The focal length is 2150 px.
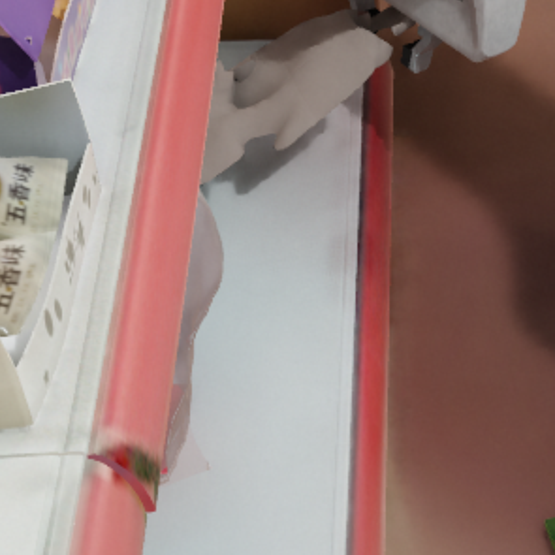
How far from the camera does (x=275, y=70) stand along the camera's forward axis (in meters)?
1.549

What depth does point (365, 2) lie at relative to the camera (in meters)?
1.595

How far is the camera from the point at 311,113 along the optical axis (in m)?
1.523

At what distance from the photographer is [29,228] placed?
87.2 cm

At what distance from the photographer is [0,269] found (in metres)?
0.841

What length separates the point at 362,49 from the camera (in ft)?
5.013

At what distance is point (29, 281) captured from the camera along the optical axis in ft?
2.761

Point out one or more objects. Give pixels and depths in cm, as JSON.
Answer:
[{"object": "grey cloth", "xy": [249, 93], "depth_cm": 155.6}]

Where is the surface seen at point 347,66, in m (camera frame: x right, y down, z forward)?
(0.050, -0.150, 1.528)

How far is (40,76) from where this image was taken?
93.4 cm

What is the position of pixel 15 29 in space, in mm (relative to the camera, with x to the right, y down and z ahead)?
(-110, -105, 911)

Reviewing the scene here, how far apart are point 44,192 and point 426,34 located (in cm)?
69.2
